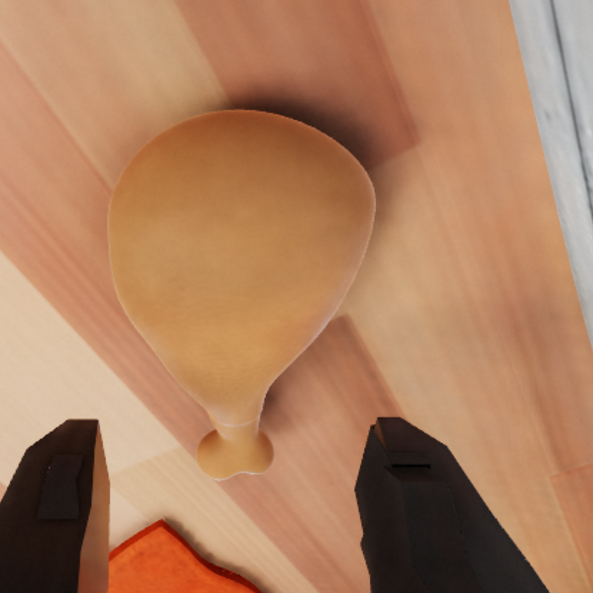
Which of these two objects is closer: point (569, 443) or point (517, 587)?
point (517, 587)

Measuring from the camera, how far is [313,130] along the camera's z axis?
0.294 feet

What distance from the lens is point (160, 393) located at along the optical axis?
0.451 ft

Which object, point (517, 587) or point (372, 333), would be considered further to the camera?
point (372, 333)

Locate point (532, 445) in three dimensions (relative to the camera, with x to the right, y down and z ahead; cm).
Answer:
(6.5, 4.3, 16.5)

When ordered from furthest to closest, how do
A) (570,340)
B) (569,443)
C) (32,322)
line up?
(569,443), (570,340), (32,322)

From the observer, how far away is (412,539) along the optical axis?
0.247ft

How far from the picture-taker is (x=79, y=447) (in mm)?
80

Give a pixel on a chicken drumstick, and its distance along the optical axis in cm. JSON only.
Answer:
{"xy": [212, 257], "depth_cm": 8.1}

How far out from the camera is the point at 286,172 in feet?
0.267

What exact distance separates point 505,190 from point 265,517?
0.122 m

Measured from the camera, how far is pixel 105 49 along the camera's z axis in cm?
9.0

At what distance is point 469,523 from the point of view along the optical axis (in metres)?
0.081

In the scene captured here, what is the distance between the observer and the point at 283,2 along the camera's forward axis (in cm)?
9.1

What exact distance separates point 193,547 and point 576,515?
0.415ft

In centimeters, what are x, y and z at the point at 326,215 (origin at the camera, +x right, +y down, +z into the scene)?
(0.4, -1.3, 8.5)

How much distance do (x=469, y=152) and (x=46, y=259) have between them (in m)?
0.092

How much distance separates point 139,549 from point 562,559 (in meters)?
0.148
